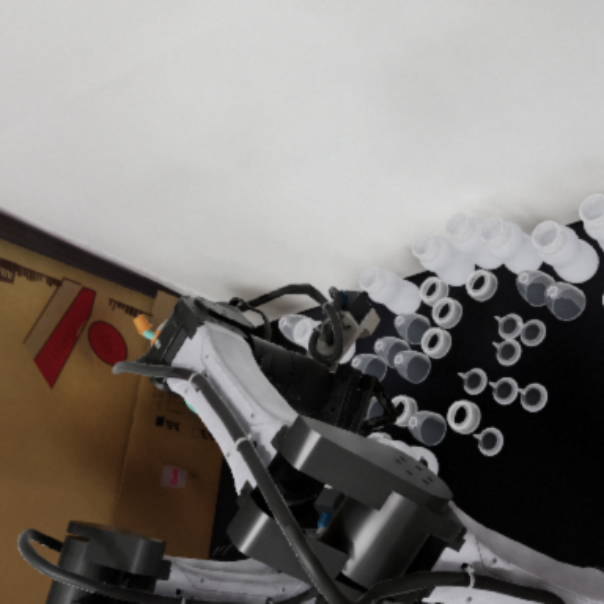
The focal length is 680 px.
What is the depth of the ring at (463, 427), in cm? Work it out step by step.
Physical size ≈ 4.4 cm
Opposite edges: (456, 432), (471, 402)
Size in the image = √((471 - 456)² + (432 - 402)²) = 34 px
Distance = focal length · physical size / size in the image = 680 · 4.4 / 34 = 88.0 cm
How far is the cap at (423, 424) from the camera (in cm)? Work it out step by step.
Physical size ≈ 5.6 cm
Opposite edges: (408, 417), (444, 435)
Size in the image = √((444 - 408)² + (435 - 417)²) = 40 px
Distance = focal length · physical size / size in the image = 680 · 5.6 / 40 = 95.2 cm
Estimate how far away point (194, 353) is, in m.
0.554
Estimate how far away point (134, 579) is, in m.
0.619
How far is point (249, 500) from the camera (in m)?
0.435
